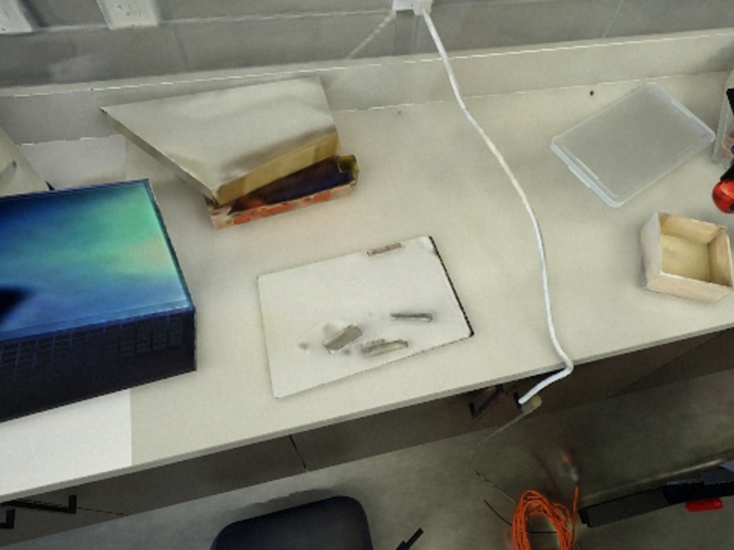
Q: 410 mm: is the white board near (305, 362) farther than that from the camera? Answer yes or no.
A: yes
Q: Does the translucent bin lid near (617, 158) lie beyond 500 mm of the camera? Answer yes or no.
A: yes
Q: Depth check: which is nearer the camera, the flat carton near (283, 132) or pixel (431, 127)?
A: flat carton near (283, 132)
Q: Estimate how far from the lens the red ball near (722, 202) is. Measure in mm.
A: 818
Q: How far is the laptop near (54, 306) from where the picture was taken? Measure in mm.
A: 804
